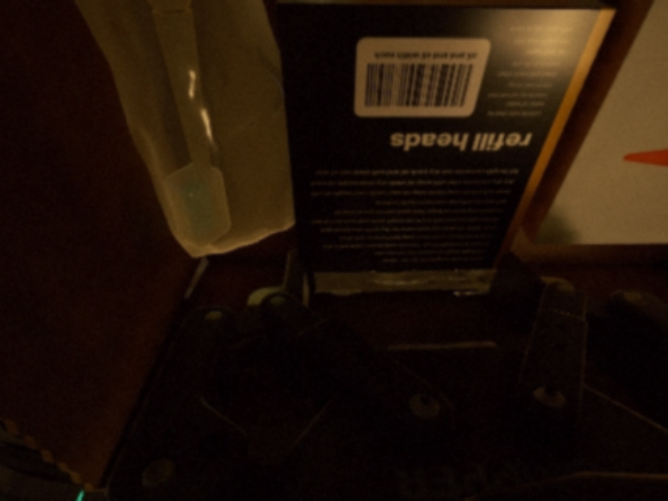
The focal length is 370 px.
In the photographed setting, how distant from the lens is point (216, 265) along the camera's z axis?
17.4cm

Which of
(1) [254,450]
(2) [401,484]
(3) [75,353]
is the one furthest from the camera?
(1) [254,450]

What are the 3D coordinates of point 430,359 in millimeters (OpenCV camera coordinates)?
(25, 28, 95)

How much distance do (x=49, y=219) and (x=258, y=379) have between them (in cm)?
8.2

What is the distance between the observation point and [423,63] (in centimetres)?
9.6

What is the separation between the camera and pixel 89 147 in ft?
0.32

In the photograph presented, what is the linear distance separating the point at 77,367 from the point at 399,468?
0.282ft

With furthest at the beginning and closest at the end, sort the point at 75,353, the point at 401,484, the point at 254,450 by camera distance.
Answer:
the point at 254,450
the point at 75,353
the point at 401,484

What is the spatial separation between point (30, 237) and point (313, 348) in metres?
0.07

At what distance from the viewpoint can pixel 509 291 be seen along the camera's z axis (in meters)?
0.14

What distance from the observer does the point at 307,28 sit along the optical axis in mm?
91

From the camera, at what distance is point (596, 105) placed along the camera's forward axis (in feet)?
0.33

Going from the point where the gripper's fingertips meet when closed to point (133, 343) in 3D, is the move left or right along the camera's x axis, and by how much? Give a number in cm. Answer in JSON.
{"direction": "left", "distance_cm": 9.3}

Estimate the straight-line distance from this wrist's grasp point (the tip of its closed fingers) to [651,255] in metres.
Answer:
0.13

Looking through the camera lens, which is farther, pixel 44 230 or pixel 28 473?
pixel 28 473

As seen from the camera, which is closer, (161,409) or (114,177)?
(161,409)

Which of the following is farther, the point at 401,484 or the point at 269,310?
the point at 269,310

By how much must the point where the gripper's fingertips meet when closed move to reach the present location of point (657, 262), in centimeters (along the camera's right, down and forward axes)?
(13.7, 0.3, 1.1)

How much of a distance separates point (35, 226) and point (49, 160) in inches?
0.59

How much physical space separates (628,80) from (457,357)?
83 millimetres

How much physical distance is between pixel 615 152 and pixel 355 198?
0.258ft

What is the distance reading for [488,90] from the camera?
3.99 inches

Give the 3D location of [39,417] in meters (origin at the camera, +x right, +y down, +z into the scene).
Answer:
(-0.068, 0.039, 0.089)

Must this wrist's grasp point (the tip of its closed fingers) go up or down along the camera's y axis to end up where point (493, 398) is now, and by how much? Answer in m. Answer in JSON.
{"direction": "down", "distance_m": 0.030}

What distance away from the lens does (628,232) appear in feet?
0.43

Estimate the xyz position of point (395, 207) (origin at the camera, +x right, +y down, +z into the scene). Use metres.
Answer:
(0.021, -0.015, 0.129)

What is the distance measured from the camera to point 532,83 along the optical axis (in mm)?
100
